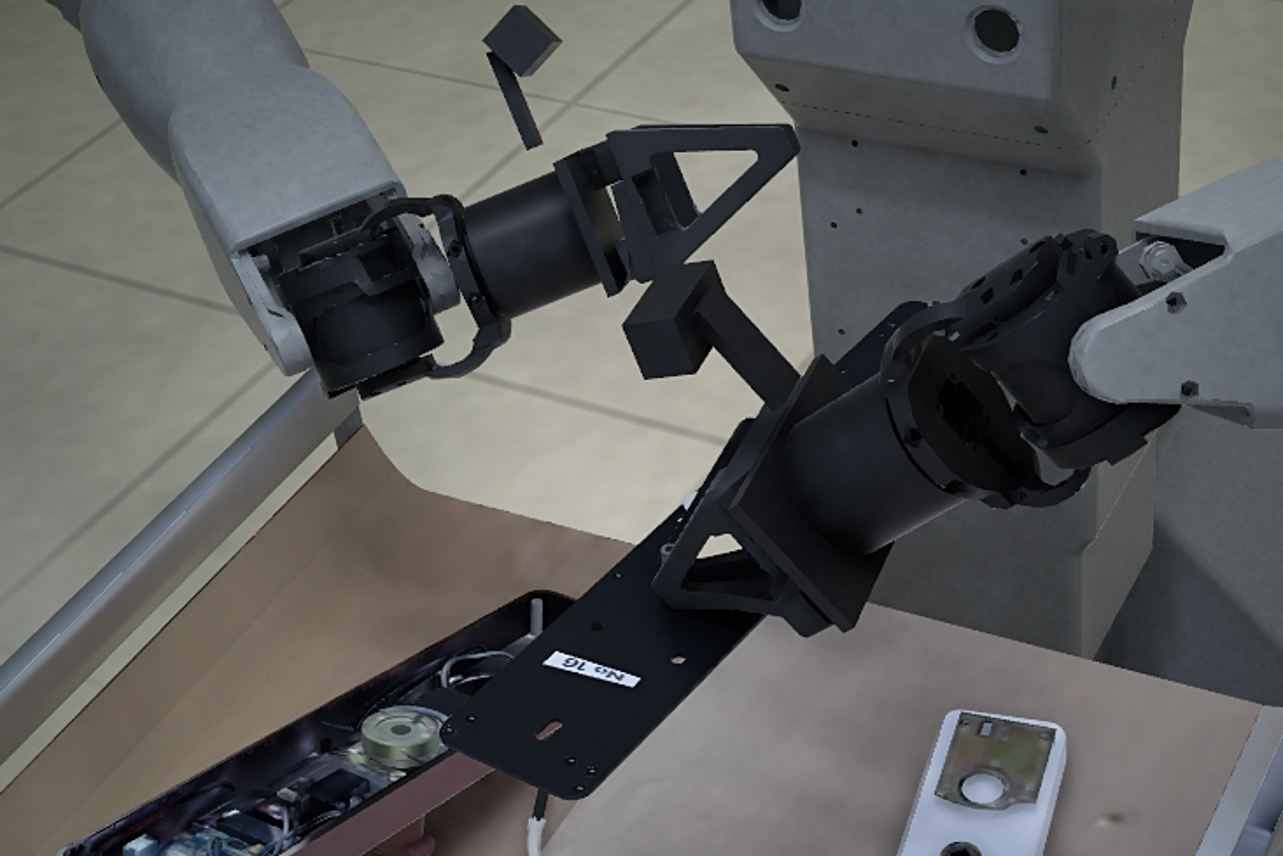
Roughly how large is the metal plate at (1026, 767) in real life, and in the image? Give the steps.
True size: about 4.9 cm
Opposite edges: (948, 750), (1042, 776)
Size in pixels = sqrt((1042 - 948)^2 + (776 - 750)^2) = 98 px
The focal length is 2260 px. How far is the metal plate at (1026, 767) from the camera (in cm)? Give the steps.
Depth = focal length * true size / size in pixels = 2260 * 4.9 / 98 = 113.0 cm
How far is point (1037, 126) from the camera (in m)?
1.179
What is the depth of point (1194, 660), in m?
1.645
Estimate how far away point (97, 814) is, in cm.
119.5
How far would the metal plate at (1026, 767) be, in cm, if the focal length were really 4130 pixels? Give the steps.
Depth = focal length * true size / size in pixels = 4130 * 4.9 / 98 = 206.5 cm
